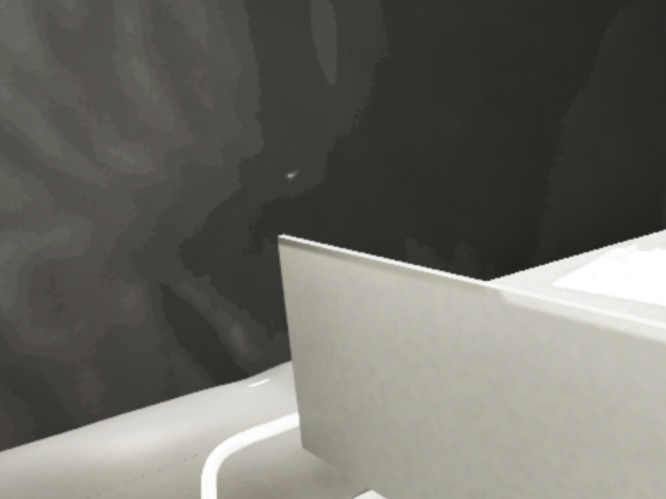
Between the monitor seen at (x=571, y=469) and point (x=626, y=273), the one that comes first in depth is the monitor seen at (x=571, y=469).
Of point (x=641, y=245) and point (x=633, y=394), the camera is closer to point (x=633, y=394).
The camera is separated from point (x=327, y=397) by one hundred centimetres.
distance from point (x=662, y=385) to the monitor seen at (x=571, y=469) is roughly fourteen centimetres
Between point (x=662, y=385) and point (x=372, y=284), the one that lies farther from the camera is point (x=372, y=284).
Between point (x=665, y=417) and point (x=641, y=245), the distance is one hundred eighty centimetres.
